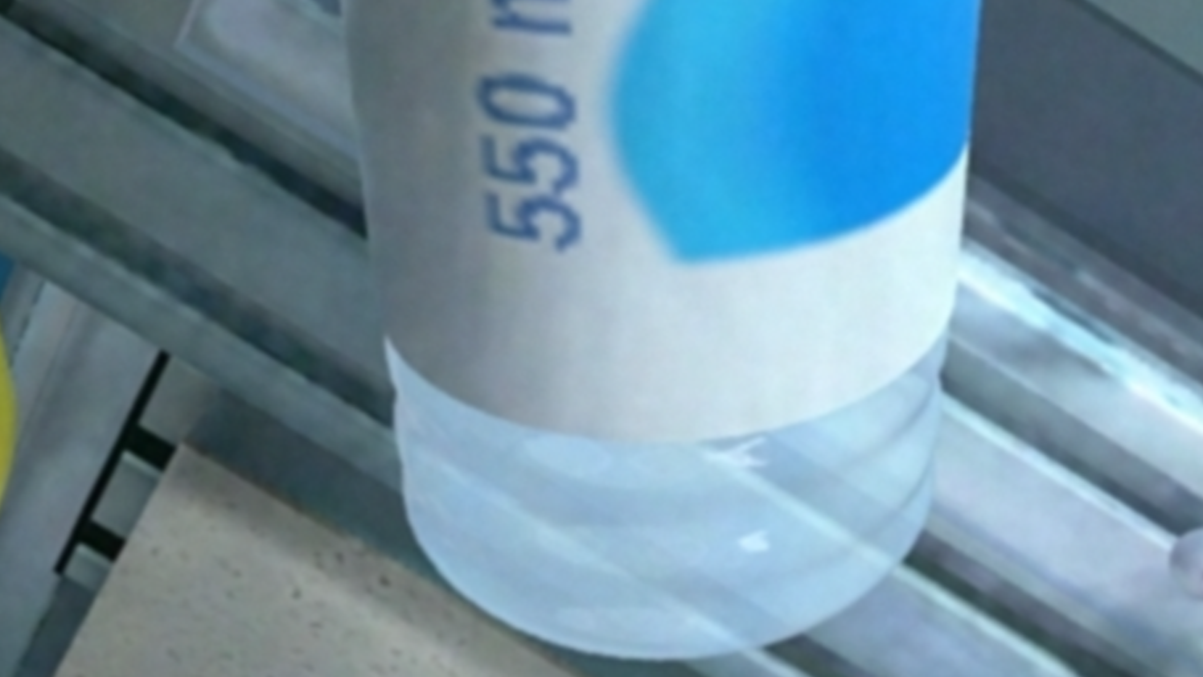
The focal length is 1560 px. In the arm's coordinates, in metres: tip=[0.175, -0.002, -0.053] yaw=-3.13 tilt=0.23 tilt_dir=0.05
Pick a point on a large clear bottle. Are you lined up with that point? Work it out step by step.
Large clear bottle: pixel (765, 91)
Going straight down, the gripper lands at: (774, 134)
Error right in the image ≈ -0.001 m
Error up in the image ≈ 0.004 m
Image right, in the arm's axes = (cos(yaw), sin(yaw)) = (cos(-3.13), sin(-3.13)) = (-1.000, -0.012)
Image up, in the arm's axes = (-sin(yaw), cos(yaw)) = (0.012, -1.000)
Move = error right × image right + error up × image up = -0.001 × (-1.000, -0.012) + 0.004 × (0.012, -1.000) = (0.001, -0.004) m
Goal = tip + move = (0.175, -0.002) + (0.001, -0.004) = (0.176, -0.006) m
Length of the move = √(0.001² + (-0.004)²) = 0.004 m
Lined up (within 0.02 m)? 0.004 < 0.02, so yes
